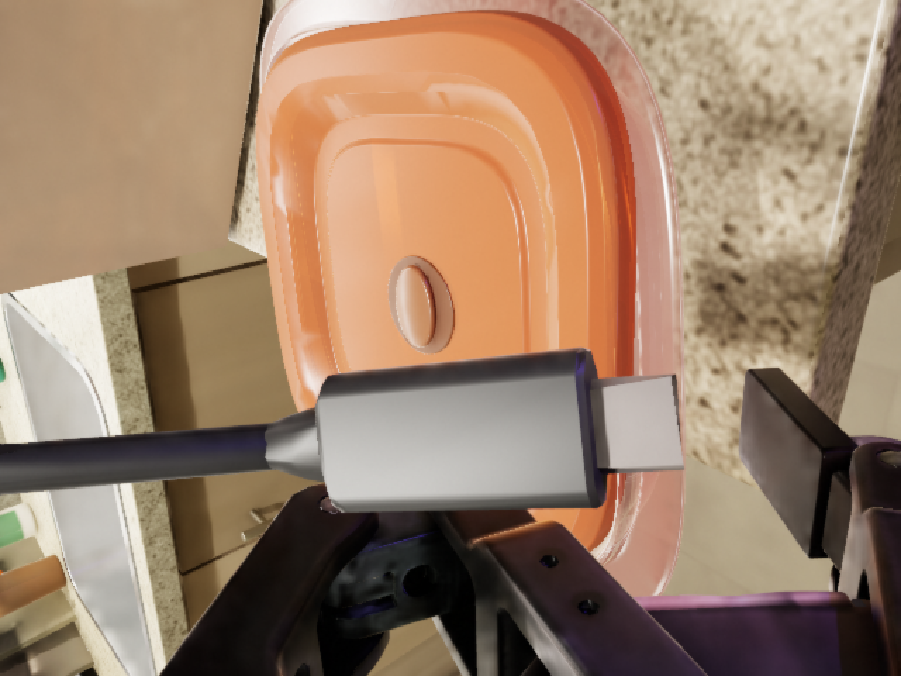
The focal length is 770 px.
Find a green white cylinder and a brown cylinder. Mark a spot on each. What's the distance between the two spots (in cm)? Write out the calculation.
Green white cylinder: pixel (20, 521), depth ≈ 123.2 cm
Brown cylinder: pixel (54, 579), depth ≈ 117.1 cm
Difference across the image ≈ 11.2 cm
Depth difference = 123.2 − 117.1 = 6.1 cm
Distance = √(difference across the image² + depth difference²) = √(11.2² + 6.1²) = 12.8 cm
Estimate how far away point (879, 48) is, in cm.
16.9
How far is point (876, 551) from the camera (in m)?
0.093
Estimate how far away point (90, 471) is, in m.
0.075
